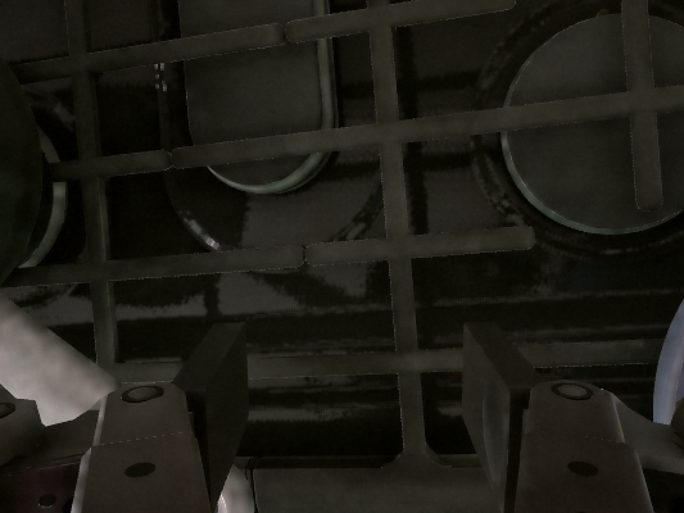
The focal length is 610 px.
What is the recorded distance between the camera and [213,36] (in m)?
0.284

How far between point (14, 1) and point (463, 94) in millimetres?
282

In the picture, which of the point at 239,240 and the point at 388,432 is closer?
the point at 388,432

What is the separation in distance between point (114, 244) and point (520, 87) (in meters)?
0.248

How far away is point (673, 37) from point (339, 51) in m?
0.163

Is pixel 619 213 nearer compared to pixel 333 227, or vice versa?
pixel 619 213

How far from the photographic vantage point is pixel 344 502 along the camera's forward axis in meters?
0.278

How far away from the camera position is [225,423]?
0.109 m

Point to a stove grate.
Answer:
(401, 476)

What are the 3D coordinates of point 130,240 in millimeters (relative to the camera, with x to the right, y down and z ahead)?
(-127, -10, 370)

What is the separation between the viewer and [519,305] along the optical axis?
321 millimetres

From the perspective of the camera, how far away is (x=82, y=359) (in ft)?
0.637

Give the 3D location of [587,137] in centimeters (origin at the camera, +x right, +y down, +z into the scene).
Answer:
(11.4, -5.5, 28.4)

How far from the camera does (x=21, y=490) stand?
79 mm

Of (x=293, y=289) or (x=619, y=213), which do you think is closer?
(x=619, y=213)

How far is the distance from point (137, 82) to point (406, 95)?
0.160 m

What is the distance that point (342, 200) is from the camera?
0.337 meters

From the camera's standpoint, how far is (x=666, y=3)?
0.300 metres
